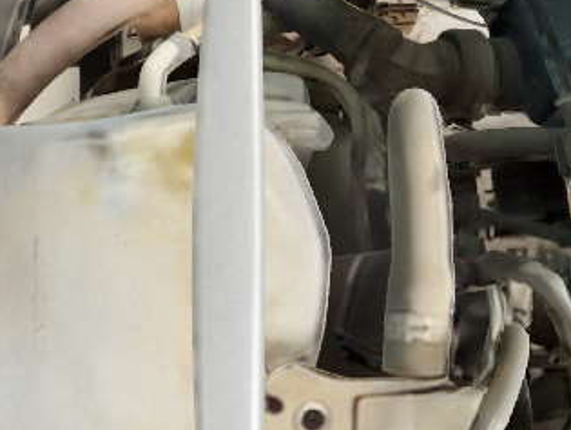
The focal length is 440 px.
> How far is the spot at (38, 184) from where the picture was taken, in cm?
13.2 cm
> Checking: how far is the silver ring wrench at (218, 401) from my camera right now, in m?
0.056 m
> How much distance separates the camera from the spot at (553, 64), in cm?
16.0 cm
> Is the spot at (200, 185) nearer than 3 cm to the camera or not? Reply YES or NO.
NO
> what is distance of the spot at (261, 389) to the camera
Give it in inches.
2.3 in
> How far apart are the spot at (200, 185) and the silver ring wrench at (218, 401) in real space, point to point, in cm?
3.1 cm
